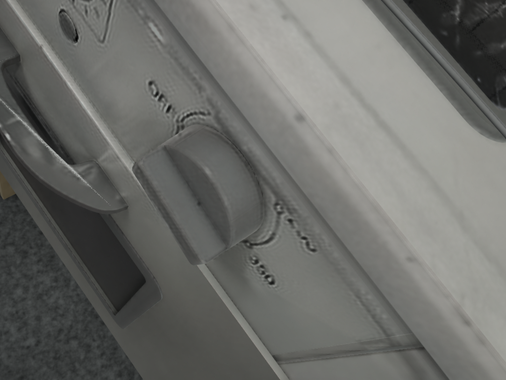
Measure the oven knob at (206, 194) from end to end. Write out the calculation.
Physical size: about 3.9 cm
Edges: (171, 138), (237, 243)
Size in pixels = sqrt((237 - 171)^2 + (243 - 138)^2) = 124 px
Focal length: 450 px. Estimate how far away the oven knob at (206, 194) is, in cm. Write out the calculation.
Depth = focal length * physical size / size in pixels = 450 * 3.9 / 124 = 14.2 cm
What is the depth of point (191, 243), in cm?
13.7
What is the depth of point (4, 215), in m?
0.650
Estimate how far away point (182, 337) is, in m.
0.267
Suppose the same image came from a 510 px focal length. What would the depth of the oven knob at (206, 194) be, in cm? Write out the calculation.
Depth = focal length * physical size / size in pixels = 510 * 3.9 / 124 = 16.0 cm
